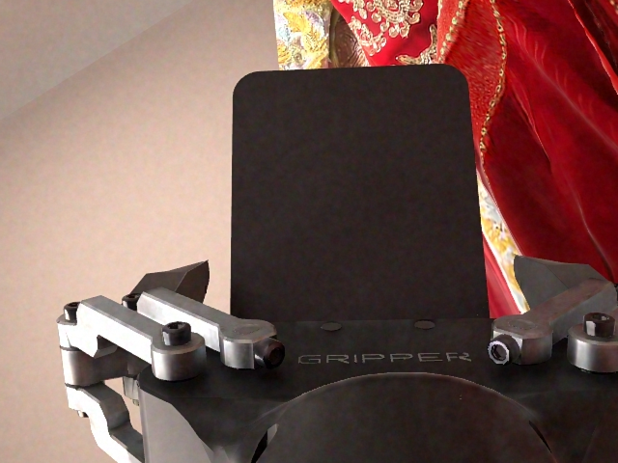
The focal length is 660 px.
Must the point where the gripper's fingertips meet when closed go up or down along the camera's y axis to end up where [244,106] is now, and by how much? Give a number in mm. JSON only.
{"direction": "up", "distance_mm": 54}

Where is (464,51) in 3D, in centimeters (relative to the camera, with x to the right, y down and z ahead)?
(16.4, -19.0, 69.8)

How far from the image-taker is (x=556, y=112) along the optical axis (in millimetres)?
674

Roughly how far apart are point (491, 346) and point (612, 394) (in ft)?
0.070

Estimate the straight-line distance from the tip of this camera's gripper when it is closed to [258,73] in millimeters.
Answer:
76

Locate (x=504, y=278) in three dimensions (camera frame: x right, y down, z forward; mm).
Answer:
(252, 60, 854)

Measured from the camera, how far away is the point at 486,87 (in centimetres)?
71.0

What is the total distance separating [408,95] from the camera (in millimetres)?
240

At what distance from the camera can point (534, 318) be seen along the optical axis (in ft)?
0.419

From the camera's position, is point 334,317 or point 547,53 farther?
point 547,53

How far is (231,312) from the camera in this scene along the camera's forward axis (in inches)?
8.74

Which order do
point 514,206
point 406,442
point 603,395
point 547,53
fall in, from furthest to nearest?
point 514,206
point 547,53
point 603,395
point 406,442

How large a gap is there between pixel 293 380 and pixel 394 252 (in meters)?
0.111

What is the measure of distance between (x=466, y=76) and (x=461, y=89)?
19.65 inches

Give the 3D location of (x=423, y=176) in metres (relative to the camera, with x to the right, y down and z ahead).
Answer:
(0.040, -0.019, 0.231)

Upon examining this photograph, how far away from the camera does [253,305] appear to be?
0.222m

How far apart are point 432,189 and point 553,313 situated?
105 millimetres

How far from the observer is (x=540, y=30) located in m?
0.652

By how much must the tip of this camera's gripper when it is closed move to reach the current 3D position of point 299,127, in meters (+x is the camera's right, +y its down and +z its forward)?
(-0.021, -0.046, 0.001)

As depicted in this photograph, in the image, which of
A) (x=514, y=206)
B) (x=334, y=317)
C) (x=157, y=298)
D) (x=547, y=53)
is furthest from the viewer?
(x=514, y=206)

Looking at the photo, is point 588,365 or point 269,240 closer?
point 588,365

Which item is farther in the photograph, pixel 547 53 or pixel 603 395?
pixel 547 53

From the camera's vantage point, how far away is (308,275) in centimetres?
22.4

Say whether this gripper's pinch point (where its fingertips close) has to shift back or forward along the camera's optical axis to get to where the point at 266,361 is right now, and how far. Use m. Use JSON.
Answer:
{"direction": "back", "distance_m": 0.117}

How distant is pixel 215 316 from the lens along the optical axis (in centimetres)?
13.4

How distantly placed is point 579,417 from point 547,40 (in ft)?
2.015

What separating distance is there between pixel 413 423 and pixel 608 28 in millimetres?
582
